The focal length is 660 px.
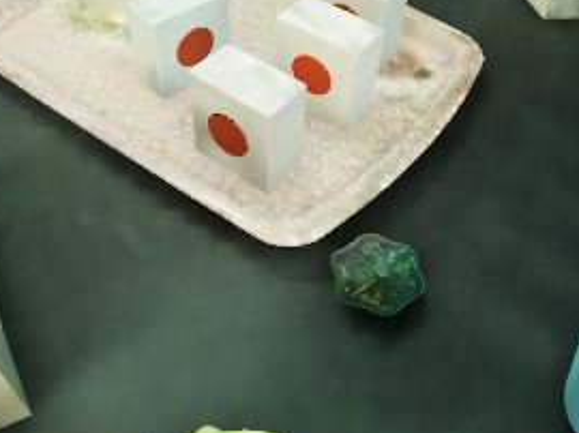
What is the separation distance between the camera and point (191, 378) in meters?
0.19

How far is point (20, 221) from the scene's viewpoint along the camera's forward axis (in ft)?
0.74

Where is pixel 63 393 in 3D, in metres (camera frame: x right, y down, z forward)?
(-0.069, 0.053, 0.188)

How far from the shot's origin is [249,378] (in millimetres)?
195

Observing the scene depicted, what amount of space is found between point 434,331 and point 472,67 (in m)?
0.12

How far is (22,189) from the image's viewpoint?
0.24m

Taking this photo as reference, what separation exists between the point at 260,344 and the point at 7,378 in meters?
0.08

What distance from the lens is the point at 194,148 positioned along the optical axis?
0.25m

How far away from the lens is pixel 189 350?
199mm

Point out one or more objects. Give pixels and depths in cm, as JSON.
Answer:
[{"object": "white block", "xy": [320, 46], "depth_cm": 23.2}]

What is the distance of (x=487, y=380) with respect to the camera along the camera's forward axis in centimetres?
19.8

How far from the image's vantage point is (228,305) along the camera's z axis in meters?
0.21

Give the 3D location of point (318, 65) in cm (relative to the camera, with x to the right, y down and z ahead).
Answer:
(1.1, -5.6, 23.8)
